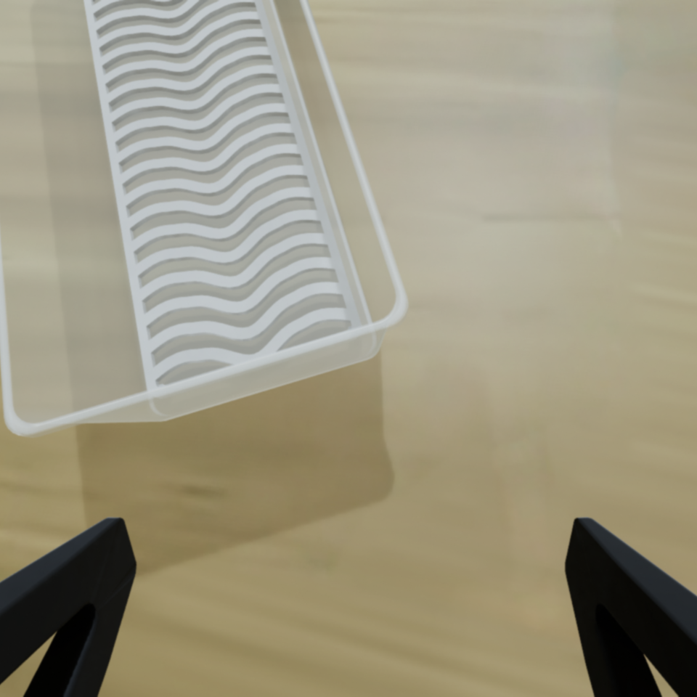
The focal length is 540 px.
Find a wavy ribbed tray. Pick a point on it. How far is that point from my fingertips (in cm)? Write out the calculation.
Where the fingertips would meet: pixel (349, 541), depth ~ 10.5 cm
Wavy ribbed tray: pixel (207, 146), depth ~ 23.0 cm
Forward = object depth - fingertip depth = 23.0 - 10.5 = 12.5 cm
Right of the fingertips ~ -6.8 cm
Down from the fingertips ~ -12.4 cm
Straight-line distance = sqrt(forward**2 + right**2 + down**2) = sqrt(12.5**2 + (-6.8)**2 + (-12.4)**2) = 18.9 cm
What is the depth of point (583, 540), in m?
0.098
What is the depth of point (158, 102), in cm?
23.9
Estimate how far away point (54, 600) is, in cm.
8.1
